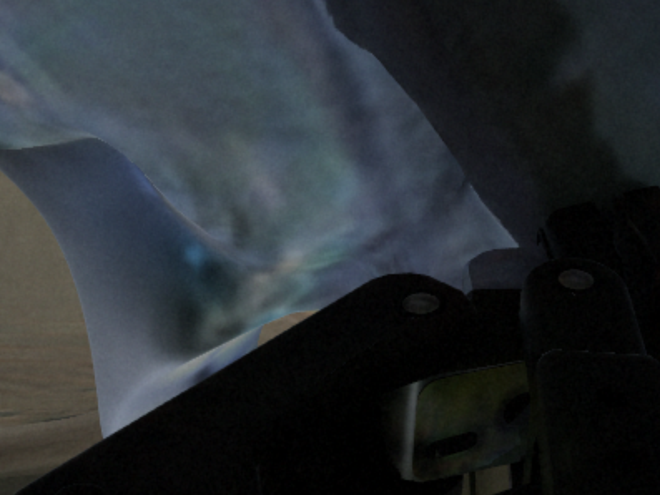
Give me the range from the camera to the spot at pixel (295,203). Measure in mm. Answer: Approximately 184 mm
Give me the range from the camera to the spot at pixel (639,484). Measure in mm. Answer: Approximately 86 mm
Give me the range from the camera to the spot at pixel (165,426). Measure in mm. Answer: Approximately 100 mm
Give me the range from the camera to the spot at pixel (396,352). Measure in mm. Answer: Approximately 113 mm
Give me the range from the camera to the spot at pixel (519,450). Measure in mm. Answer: Approximately 128 mm
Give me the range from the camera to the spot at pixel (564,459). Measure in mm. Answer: Approximately 89 mm
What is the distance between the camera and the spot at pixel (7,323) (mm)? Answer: Approximately 557 mm
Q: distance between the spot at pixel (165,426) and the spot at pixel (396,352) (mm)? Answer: Approximately 26 mm
